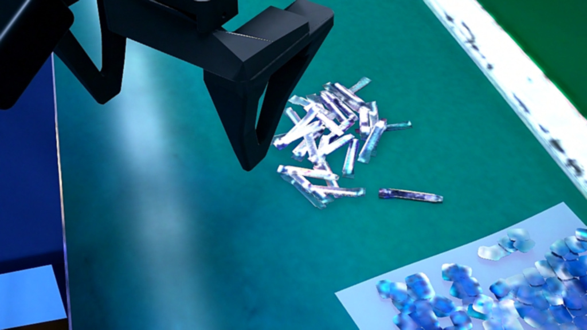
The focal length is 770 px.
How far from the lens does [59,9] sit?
0.844 feet

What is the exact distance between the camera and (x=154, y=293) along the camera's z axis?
0.40m

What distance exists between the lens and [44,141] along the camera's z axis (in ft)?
3.11

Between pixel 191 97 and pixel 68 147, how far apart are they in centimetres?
9.0

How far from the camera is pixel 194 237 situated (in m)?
0.43

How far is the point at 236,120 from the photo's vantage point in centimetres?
31.4

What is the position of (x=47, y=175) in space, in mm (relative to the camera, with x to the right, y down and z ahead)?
(-287, 12, 903)

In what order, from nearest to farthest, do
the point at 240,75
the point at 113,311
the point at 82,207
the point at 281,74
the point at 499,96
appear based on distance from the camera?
the point at 240,75 < the point at 281,74 < the point at 113,311 < the point at 82,207 < the point at 499,96

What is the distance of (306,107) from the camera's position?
20.46 inches

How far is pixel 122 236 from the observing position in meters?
0.43

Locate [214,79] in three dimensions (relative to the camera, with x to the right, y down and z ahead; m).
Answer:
(-0.030, -0.032, 0.293)

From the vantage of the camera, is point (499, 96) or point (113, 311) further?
point (499, 96)

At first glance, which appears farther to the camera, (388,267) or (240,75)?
(388,267)

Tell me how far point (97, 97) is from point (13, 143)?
23.82 inches

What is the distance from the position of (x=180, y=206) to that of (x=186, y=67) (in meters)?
0.14

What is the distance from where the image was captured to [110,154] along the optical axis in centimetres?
48.5

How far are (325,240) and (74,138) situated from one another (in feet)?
0.59

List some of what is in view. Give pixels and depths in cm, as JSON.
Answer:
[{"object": "small strip", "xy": [298, 187], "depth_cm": 46.3}]
